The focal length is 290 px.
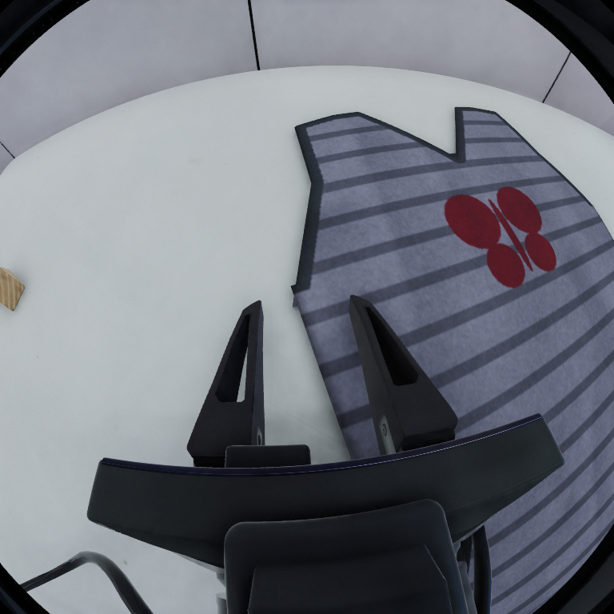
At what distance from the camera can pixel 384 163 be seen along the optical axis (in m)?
0.181

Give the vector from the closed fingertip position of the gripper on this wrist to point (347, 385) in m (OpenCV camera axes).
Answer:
(0.019, 0.036, 0.009)

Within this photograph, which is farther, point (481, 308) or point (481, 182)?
point (481, 182)

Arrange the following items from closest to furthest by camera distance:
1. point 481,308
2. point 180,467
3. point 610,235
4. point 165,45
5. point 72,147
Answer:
point 180,467 < point 481,308 < point 610,235 < point 165,45 < point 72,147

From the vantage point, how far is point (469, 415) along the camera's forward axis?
12.7 centimetres

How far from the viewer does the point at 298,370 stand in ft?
0.468

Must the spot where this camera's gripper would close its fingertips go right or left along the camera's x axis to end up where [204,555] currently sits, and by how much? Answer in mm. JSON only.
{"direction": "left", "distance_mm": 18}

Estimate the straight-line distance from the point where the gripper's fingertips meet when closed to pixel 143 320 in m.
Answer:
0.099

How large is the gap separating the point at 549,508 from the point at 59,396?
0.316 m

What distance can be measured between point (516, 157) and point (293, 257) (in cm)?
22.4

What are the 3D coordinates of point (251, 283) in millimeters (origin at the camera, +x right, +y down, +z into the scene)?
(-31, -13, 158)

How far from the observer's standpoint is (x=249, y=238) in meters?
0.168

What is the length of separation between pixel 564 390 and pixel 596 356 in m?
0.046

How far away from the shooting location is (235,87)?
232mm

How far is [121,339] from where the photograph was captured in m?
0.149

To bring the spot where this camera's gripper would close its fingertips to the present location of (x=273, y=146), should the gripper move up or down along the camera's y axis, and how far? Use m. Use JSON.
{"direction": "up", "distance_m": 0.121}

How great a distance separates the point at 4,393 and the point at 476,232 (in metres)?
0.368

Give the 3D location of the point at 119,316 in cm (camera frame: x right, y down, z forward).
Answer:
(-11.4, 0.6, 15.4)

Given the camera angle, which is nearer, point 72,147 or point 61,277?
point 61,277

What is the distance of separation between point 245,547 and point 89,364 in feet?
0.555

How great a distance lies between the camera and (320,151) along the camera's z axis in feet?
0.609

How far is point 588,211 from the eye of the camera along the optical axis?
0.573 ft

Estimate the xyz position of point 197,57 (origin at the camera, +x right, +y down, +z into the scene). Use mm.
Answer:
(-118, -270, 219)

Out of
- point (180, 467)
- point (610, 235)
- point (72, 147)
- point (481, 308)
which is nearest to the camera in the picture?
point (180, 467)

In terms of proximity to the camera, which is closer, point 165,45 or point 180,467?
point 180,467

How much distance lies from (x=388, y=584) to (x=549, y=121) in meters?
0.461

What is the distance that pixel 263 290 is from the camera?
157 millimetres
